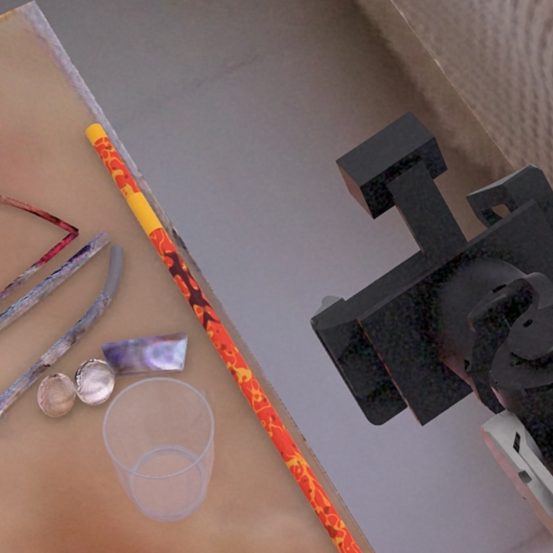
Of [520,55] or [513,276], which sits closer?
[513,276]

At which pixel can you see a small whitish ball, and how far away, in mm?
(96, 370), 1672 mm

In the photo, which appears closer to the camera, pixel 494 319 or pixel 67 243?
pixel 494 319

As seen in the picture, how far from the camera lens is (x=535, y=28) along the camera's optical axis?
6.402 feet

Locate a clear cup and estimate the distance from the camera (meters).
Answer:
(165, 455), 1.662 meters

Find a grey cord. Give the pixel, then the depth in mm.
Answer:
(104, 299), 1718 mm

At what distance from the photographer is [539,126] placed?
6.696 ft

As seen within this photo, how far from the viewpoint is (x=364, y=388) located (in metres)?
1.134

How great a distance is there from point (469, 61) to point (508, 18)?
0.469ft

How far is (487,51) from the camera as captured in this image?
6.804ft

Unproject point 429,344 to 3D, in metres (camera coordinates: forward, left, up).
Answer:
(1.108, -0.073, -0.032)

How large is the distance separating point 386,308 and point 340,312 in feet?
0.093

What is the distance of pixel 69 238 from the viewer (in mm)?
1749

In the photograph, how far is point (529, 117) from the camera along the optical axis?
205.3 cm

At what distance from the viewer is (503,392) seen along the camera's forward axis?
984 millimetres

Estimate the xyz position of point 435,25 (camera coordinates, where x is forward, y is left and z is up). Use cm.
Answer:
(216.6, -14.8, 23.2)

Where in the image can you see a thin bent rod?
(65, 241)

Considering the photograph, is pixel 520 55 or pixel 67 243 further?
pixel 520 55

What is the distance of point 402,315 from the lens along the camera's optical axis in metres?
1.104

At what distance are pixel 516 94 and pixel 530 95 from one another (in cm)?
3.3

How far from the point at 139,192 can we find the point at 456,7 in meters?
0.461
